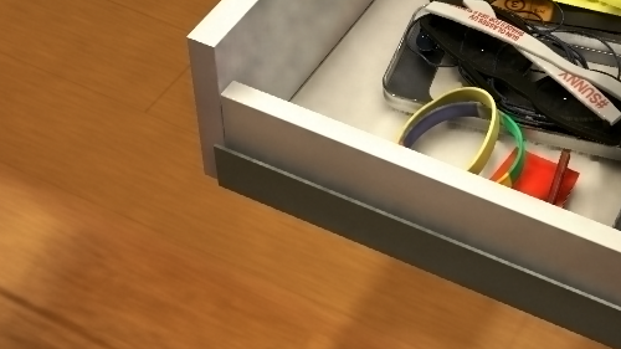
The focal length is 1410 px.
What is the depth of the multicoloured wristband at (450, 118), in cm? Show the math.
Real size ≈ 4.8 cm
Edges: (403, 135), (487, 105)
Apparent size = sqrt((487 - 403)^2 + (135 - 105)^2) = 89 px
Distance = focal length * real size / apparent size = 1410 * 4.8 / 89 = 76.0 cm
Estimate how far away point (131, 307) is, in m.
1.432
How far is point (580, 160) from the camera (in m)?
0.770
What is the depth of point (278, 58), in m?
0.758
